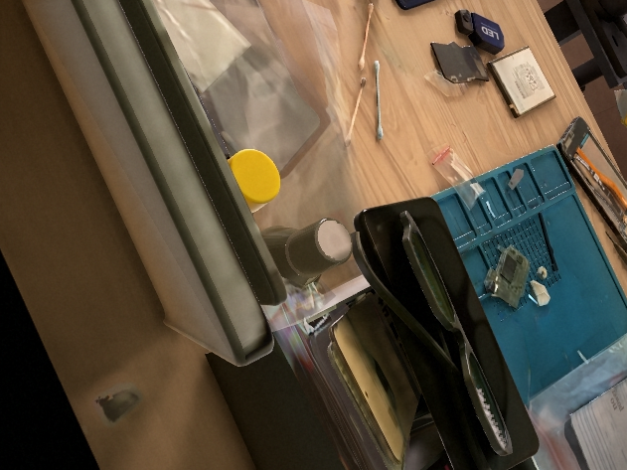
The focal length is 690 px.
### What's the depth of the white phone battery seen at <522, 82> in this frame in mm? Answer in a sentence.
Measured from the camera, the white phone battery seen at <522, 82> is 688 millimeters away.

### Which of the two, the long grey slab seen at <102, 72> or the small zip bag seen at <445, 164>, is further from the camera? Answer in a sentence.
Comparing the small zip bag seen at <445, 164> and the long grey slab seen at <102, 72>, the more distant object is the small zip bag.

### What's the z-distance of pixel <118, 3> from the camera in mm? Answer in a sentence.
The estimated depth of pixel <118, 3> from the camera is 236 millimeters.

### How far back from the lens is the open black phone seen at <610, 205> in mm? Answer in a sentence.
From the viewpoint of this photo, the open black phone seen at <610, 205> is 721 millimeters away.

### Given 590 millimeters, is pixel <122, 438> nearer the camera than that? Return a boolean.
true

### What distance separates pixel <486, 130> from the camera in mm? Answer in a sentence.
The distance between the lens and pixel <486, 130> is 637 millimeters.

